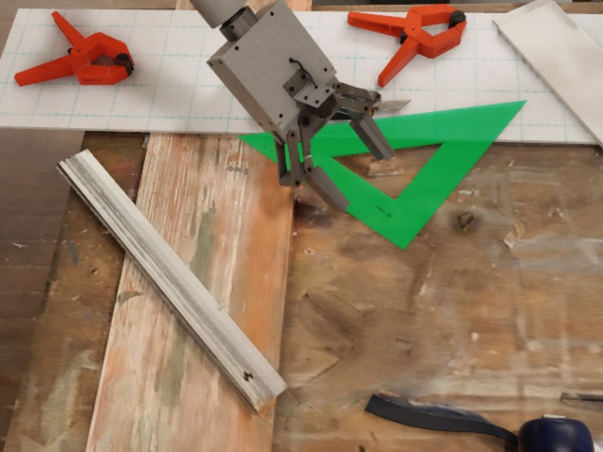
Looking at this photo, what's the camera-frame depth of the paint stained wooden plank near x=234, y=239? 88.0 cm
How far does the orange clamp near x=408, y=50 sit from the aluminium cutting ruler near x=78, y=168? 42.3 cm
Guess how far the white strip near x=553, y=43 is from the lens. 96.5 cm
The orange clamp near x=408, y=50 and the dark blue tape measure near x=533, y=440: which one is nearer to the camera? The dark blue tape measure
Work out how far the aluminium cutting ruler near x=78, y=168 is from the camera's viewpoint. 94.4 cm
